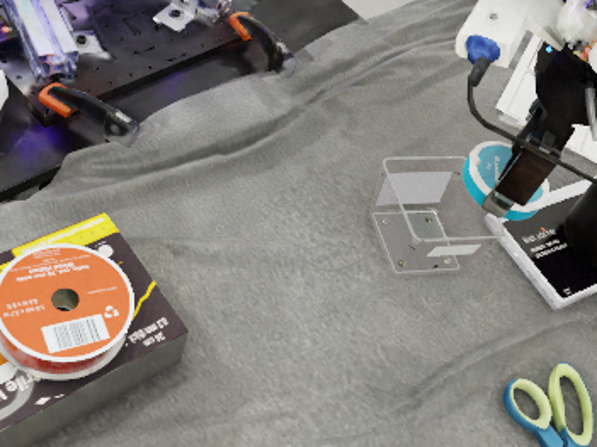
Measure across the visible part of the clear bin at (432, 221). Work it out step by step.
Physical size ≈ 11.5 cm
Edges: (432, 156), (440, 273)
Size in the image = √((440 − 432)² + (273 − 156)²) = 117 px
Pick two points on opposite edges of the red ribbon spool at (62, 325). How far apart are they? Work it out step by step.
Physical size ≈ 10.2 cm
Edges: (62, 244), (62, 380)
Size in the image = 380 − 244 = 136 px
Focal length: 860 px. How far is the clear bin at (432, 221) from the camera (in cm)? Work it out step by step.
Distance from the camera = focal length × physical size ÷ size in the image = 860 × 11.5 ÷ 117 = 84.5 cm
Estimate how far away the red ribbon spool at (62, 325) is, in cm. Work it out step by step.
Distance from the camera = focal length × physical size ÷ size in the image = 860 × 10.2 ÷ 136 = 64.5 cm
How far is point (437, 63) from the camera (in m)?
1.090
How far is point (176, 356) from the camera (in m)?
0.691
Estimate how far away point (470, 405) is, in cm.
75.8
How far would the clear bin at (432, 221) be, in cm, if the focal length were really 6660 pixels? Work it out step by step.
Distance from the camera = focal length × physical size ÷ size in the image = 6660 × 11.5 ÷ 117 = 654.6 cm
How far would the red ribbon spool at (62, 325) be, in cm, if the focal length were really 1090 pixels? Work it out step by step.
Distance from the camera = focal length × physical size ÷ size in the image = 1090 × 10.2 ÷ 136 = 81.8 cm
